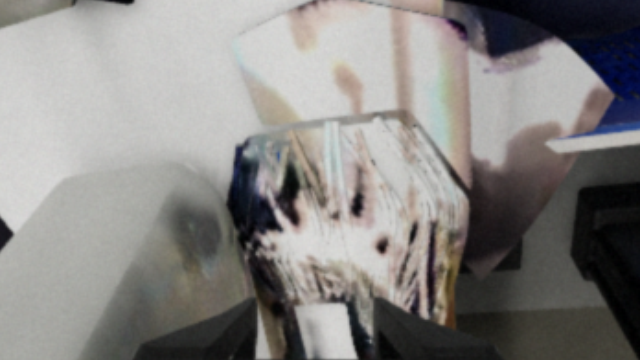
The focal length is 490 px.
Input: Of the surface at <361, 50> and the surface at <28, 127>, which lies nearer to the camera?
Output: the surface at <361, 50>
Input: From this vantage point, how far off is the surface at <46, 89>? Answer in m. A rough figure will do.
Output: 0.30 m
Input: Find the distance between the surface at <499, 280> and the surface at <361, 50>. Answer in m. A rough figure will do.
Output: 0.87 m
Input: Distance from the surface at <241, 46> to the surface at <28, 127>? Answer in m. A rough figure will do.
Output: 0.15 m
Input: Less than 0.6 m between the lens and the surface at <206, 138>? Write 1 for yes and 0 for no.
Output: 1
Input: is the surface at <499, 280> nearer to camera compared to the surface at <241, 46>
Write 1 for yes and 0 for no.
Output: 0
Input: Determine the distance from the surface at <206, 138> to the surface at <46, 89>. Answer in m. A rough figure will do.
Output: 0.10 m
